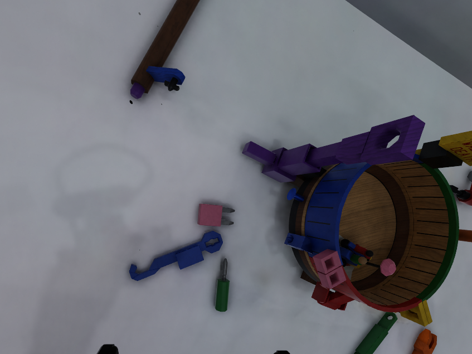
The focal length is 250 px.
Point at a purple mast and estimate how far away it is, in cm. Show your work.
Pixel: (350, 150)
Endpoints: (314, 166), (421, 134)
Apparent size = sqrt((421 - 314)^2 + (166 - 134)^2) = 112 px
Actual size ≈ 10.9 cm
Distance from the camera = focal length * actual size / apparent size = 250 * 10.9 / 112 = 24.3 cm
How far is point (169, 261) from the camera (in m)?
0.348
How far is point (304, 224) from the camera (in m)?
0.326
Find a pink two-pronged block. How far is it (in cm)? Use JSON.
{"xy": [212, 218], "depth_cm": 35.6}
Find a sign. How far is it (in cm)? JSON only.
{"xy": [466, 145], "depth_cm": 26.0}
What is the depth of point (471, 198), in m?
0.471
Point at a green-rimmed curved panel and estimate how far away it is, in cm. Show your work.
Pixel: (429, 189)
Endpoints: (420, 298), (423, 162)
Apparent size = sqrt((423 - 420)^2 + (298 - 162)^2) = 136 px
Actual size ≈ 17.1 cm
Distance from the camera = focal length * actual size / apparent size = 250 * 17.1 / 136 = 31.4 cm
